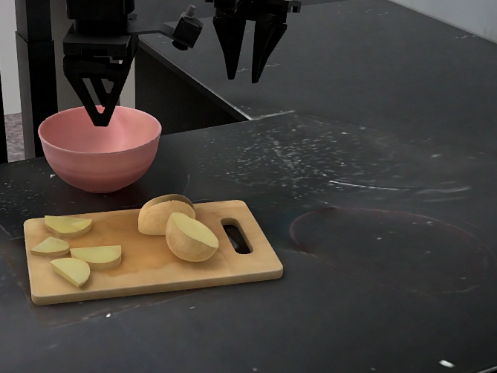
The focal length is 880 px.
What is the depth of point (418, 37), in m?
1.669
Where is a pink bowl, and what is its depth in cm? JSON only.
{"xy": [105, 172], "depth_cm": 102.5}
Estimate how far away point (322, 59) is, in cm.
154.4
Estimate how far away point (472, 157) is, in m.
1.186
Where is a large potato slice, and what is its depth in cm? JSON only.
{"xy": [74, 227], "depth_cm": 97.0}
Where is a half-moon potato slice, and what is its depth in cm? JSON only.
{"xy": [111, 259], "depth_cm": 90.8}
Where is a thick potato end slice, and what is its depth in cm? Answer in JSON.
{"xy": [68, 270], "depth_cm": 88.3}
